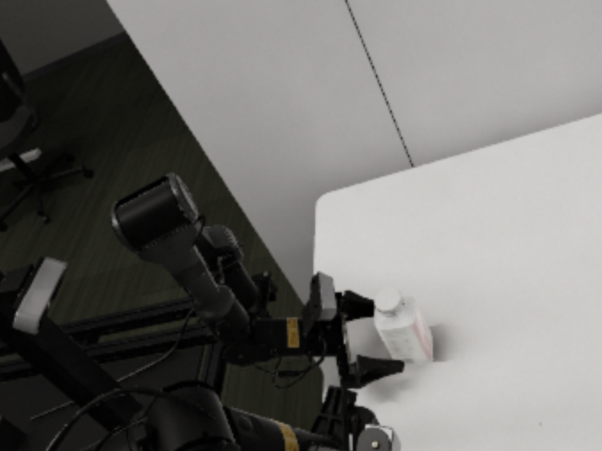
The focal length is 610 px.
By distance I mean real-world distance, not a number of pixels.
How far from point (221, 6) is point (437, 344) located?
26.30 inches

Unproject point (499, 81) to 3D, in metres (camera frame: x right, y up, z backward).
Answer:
(0.355, 0.259, -1.111)

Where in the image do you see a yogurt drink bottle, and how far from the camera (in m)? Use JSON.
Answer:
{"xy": [405, 328], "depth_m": 0.859}

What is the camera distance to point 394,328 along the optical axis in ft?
2.83

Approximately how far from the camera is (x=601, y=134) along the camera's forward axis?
1.09 m

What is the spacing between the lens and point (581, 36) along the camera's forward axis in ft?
3.42

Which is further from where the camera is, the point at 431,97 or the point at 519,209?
the point at 431,97

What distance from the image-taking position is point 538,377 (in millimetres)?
836

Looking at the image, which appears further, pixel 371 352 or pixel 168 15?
pixel 168 15

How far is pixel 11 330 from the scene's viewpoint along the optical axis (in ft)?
2.20

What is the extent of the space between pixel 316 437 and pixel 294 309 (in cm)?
162.4

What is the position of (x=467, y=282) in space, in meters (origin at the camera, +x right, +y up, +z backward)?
(0.261, -0.089, -0.986)

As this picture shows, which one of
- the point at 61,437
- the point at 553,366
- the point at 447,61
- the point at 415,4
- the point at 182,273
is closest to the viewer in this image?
the point at 61,437

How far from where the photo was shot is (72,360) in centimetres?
73.3

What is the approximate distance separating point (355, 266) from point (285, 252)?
0.41m

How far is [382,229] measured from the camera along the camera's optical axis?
45.09 inches

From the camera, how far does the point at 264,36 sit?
1.09m

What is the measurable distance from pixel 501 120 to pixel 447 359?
0.50 metres
